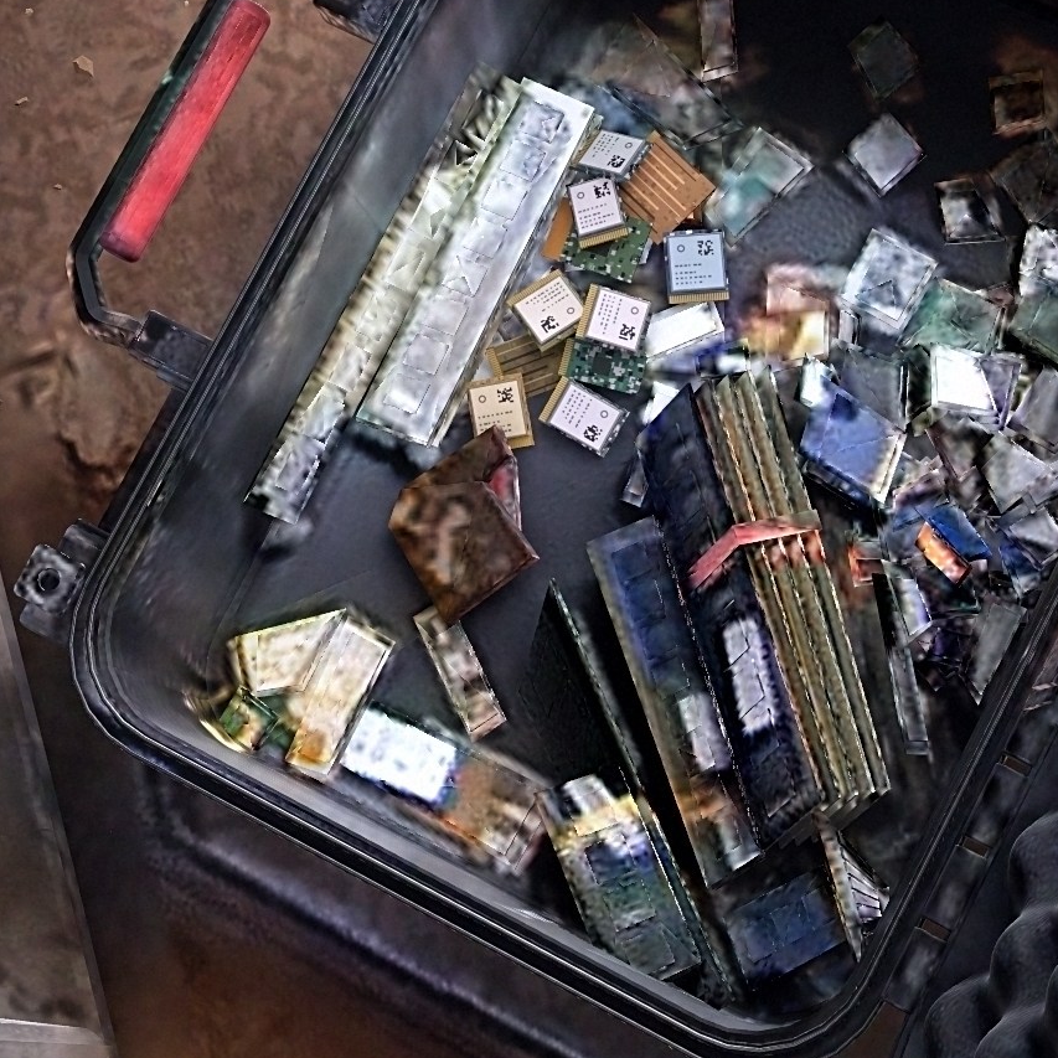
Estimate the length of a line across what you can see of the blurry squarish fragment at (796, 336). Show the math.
Physical span ≈ 2.7 cm
Endpoints: (796, 366), (798, 286)
Span in pixels = √((798 - 796)² + (366 - 286)²) = 80 px
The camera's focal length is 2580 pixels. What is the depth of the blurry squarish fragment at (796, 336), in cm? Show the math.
Distance from the camera = focal length · physical span / span in pixels = 2580 · 2.7 / 80 = 87.1 cm
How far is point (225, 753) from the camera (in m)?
0.79
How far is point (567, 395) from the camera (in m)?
0.84
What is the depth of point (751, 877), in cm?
80.9
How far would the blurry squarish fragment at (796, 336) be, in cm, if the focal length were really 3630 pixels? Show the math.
Distance from the camera = focal length · physical span / span in pixels = 3630 · 2.7 / 80 = 122.5 cm
